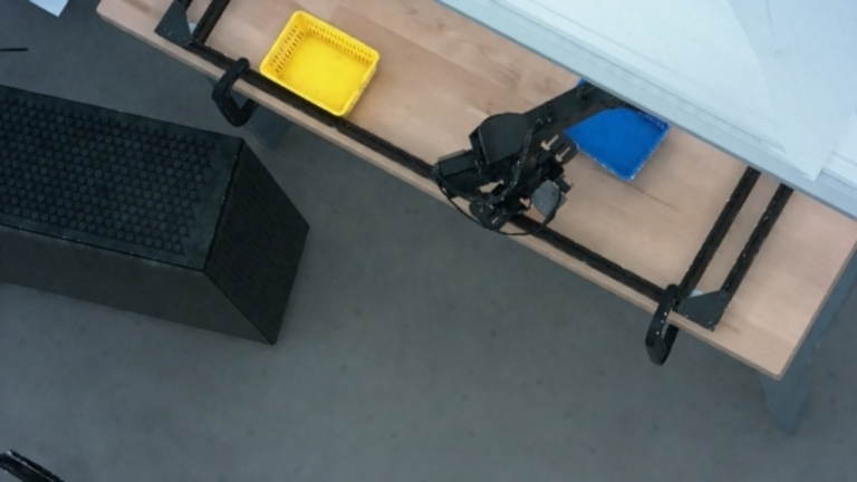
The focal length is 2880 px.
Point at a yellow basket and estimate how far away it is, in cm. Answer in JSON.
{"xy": [314, 78], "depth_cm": 441.6}
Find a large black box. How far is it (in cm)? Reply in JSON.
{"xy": [171, 208], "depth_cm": 468.6}
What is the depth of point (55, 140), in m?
4.75
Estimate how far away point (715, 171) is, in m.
4.27
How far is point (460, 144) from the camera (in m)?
4.35
